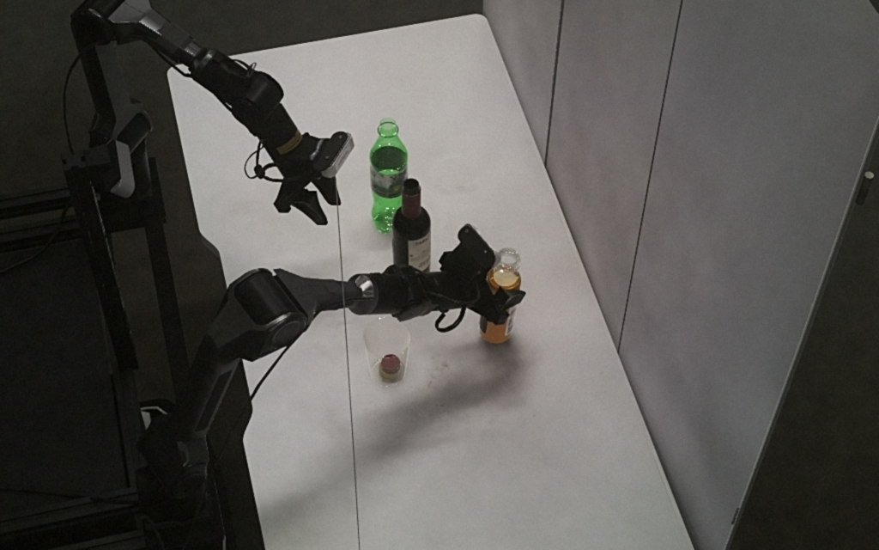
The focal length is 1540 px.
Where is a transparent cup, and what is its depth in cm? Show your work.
Location: (383, 369)
Endpoints: (387, 317), (387, 386)
Apparent size = 386 - 317 = 69 px
True size ≈ 11.2 cm
Distance = focal length * true size / apparent size = 1540 * 11.2 / 69 = 250.0 cm
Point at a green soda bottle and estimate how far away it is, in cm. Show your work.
Location: (391, 168)
Endpoints: (370, 176), (408, 175)
Apparent size = sqrt((408 - 370)^2 + (176 - 175)^2) = 38 px
True size ≈ 6.2 cm
Distance = focal length * true size / apparent size = 1540 * 6.2 / 38 = 251.3 cm
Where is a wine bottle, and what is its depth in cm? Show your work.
Location: (412, 216)
Endpoints: (391, 225), (430, 225)
Apparent size = 430 - 391 = 39 px
True size ≈ 6.1 cm
Distance = focal length * true size / apparent size = 1540 * 6.1 / 39 = 240.9 cm
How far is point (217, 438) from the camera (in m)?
3.19
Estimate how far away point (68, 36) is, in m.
3.89
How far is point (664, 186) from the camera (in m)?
2.02
